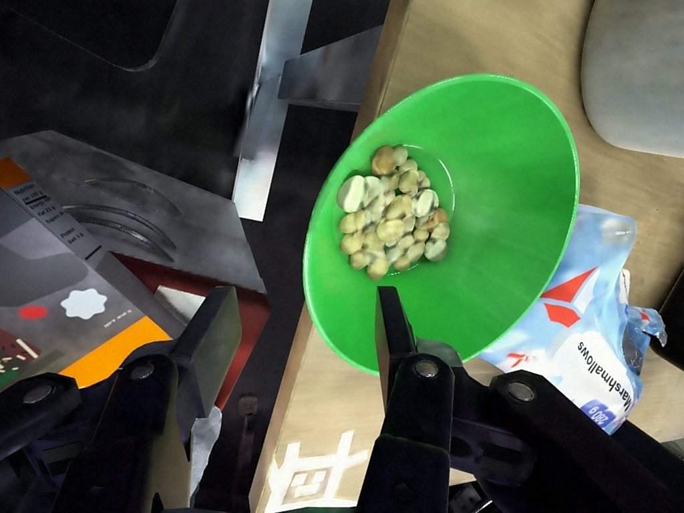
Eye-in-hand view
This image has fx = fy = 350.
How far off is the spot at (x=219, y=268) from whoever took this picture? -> approx. 48.0 centimetres
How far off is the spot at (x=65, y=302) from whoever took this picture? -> approx. 31.4 centimetres
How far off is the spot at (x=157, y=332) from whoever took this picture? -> approx. 35.6 centimetres
